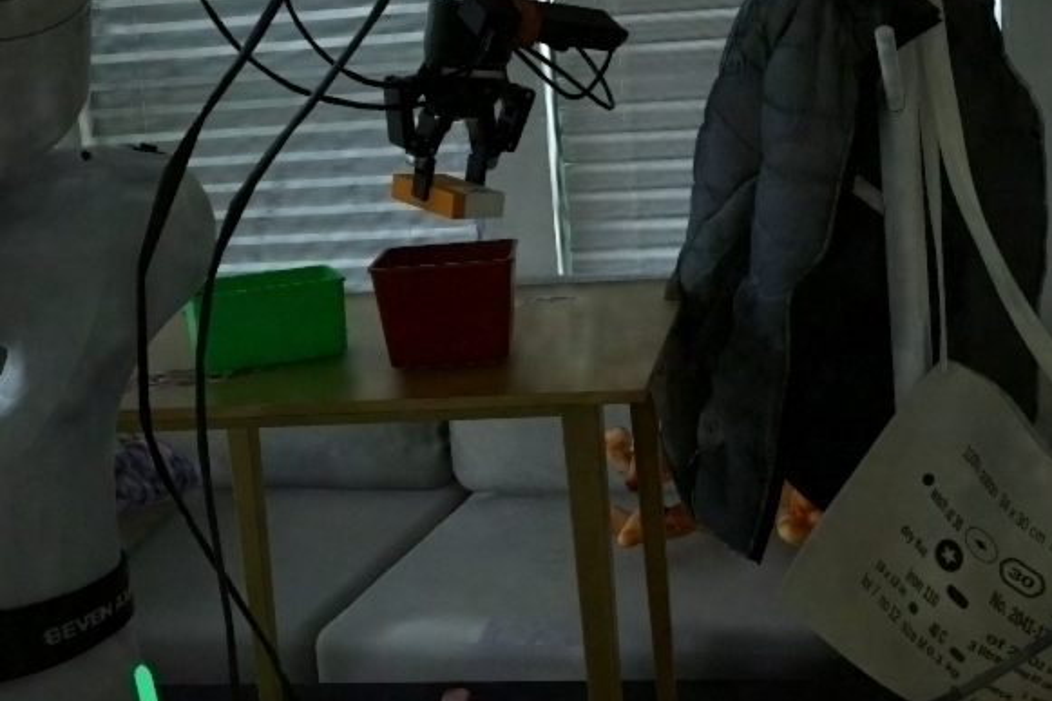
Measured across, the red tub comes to 0.12 m.
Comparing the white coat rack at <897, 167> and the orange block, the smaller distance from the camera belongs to the orange block.
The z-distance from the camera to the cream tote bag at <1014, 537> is 1.21 m.
